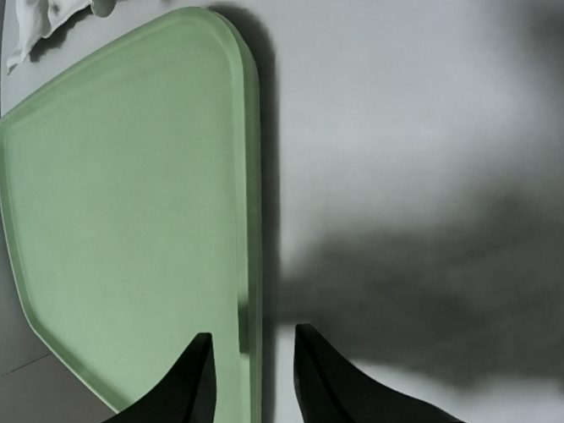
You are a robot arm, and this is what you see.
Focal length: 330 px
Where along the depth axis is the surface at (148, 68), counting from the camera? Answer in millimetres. 139 millimetres
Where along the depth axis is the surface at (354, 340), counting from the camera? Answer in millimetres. 113 millimetres
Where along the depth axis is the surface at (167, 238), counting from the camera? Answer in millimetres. 151 millimetres
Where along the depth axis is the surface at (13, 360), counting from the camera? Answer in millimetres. 330 millimetres
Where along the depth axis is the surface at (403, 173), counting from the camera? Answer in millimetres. 96 millimetres
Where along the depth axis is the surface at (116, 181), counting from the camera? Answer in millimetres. 167 millimetres
